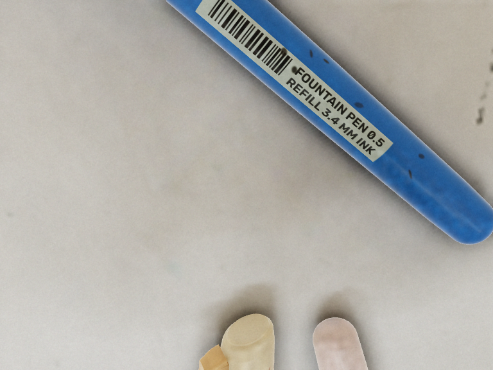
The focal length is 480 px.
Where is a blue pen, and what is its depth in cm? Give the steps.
Location: (377, 137)
Opposite edges: (318, 129), (358, 82)
Span in the image = sqrt((358 - 318)^2 + (129 - 82)^2) = 62 px
Real span: about 1.1 cm
Distance = focal length * real span / span in the image = 480 * 1.1 / 62 = 8.5 cm
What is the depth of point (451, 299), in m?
0.11
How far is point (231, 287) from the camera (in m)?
0.11
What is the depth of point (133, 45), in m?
0.10
